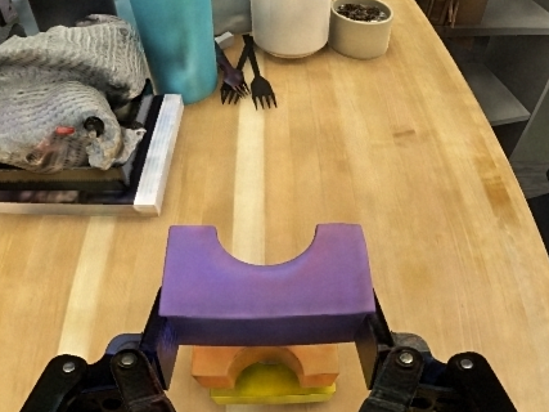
What's the depth to the blue tumbler @ (167, 32), in inches? Just the number.
=> 13.7
Need depth of the small bowl @ (347, 34) from the camera. Measure in inches. Just the number.
=> 17.8
From this vantage point, how far off is the purple block @ (205, 294), in inches? Just the number.
=> 5.5
how far away is pixel (526, 273) from the camera in this shot
Measure in inches. Just the number.
=> 11.8
